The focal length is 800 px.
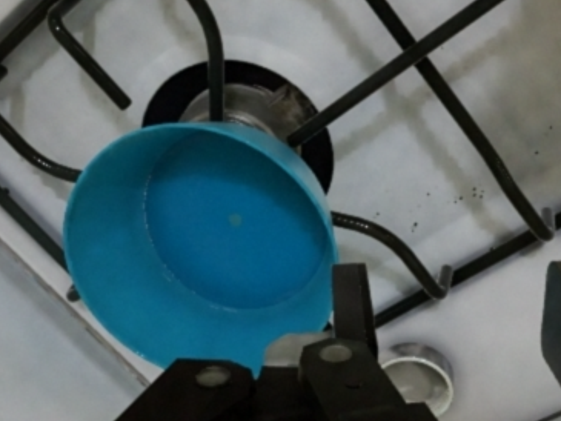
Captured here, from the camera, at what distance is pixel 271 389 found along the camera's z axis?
12.2cm

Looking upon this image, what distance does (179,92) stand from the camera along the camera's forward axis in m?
0.475

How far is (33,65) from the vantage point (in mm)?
422

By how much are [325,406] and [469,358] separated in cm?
33.3

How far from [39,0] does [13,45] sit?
2.5 cm

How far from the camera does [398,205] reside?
41.8 cm

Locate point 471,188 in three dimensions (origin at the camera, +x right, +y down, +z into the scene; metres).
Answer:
(0.097, -0.011, 0.404)

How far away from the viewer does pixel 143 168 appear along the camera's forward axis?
1.238 feet

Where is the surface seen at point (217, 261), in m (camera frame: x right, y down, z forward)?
(-0.030, 0.025, 0.392)

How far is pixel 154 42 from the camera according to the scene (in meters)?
0.404

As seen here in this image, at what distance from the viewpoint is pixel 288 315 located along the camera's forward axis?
37.8 cm

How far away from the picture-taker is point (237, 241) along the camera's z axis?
385 mm

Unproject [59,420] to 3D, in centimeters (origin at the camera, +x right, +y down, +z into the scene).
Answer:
(-11.8, 11.3, 43.5)

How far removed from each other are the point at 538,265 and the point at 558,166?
0.161 feet

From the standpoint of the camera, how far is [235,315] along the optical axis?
1.291ft

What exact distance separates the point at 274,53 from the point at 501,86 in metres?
0.110
